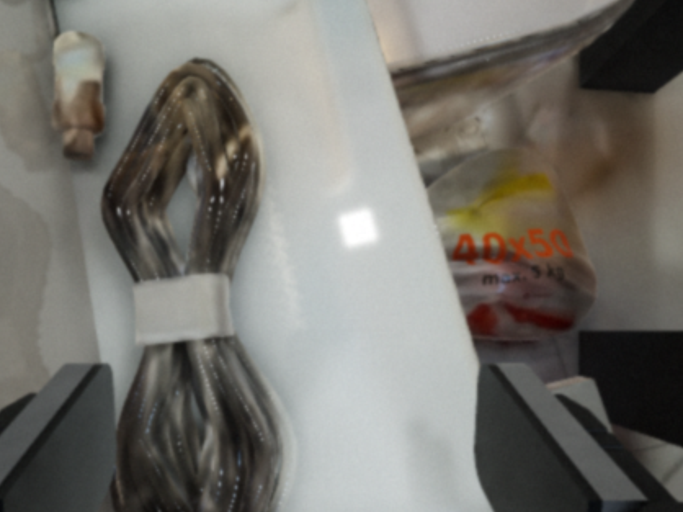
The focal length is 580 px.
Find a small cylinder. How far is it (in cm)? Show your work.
Pixel: (80, 82)
Endpoints: (77, 31), (77, 159)
Size in pixels = 159 - 31 = 128 px
Real size ≈ 4.8 cm
Depth = focal length × real size / size in pixels = 580 × 4.8 / 128 = 21.8 cm
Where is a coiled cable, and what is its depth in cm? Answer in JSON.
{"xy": [208, 128], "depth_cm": 20.6}
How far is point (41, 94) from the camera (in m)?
0.218
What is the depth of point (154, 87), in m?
0.233
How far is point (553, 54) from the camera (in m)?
0.776
